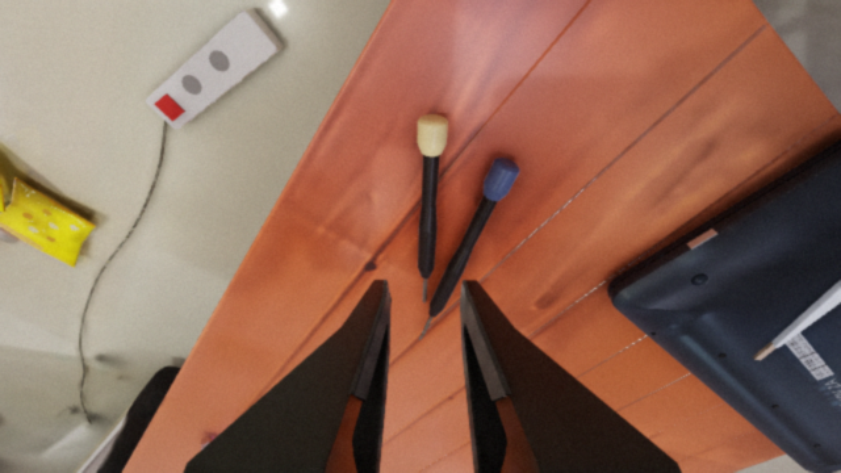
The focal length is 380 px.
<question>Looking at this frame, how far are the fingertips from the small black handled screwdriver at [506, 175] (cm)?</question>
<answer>About 7.0 cm.</answer>
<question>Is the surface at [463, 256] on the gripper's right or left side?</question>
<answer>The answer is right.</answer>
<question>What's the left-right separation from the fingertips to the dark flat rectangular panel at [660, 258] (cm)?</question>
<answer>Probably 12.4 cm right.</answer>
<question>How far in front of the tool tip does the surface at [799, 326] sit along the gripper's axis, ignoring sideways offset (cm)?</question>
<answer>That'd be 4.2 cm.</answer>
